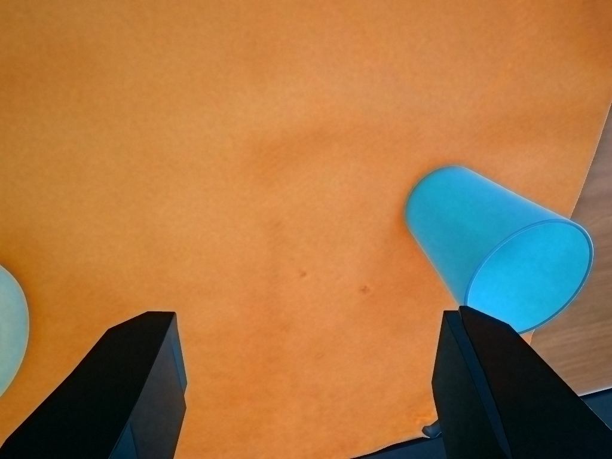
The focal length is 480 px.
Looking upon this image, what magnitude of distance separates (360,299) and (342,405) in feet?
0.214

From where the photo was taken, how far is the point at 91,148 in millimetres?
141

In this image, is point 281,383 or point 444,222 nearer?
point 444,222

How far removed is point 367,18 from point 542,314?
10.7cm

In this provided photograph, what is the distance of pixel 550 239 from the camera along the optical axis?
156 mm

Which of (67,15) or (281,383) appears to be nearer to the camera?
(67,15)

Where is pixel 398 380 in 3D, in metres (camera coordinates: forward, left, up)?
(0.234, -0.045, -0.074)

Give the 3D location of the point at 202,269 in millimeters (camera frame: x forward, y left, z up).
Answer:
(172, 37, -14)

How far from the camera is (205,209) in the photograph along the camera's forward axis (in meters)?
0.161

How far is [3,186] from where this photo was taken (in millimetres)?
140

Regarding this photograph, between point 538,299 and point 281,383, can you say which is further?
point 281,383

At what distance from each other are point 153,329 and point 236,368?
0.122 meters

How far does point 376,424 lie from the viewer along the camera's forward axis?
24.7 centimetres

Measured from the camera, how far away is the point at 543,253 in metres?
0.160

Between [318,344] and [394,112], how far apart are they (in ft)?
0.339

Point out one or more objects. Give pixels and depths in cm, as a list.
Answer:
- blue cup (517, 268): 16.7 cm

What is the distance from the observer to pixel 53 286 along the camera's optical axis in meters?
0.161

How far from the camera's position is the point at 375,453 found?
12.54 inches
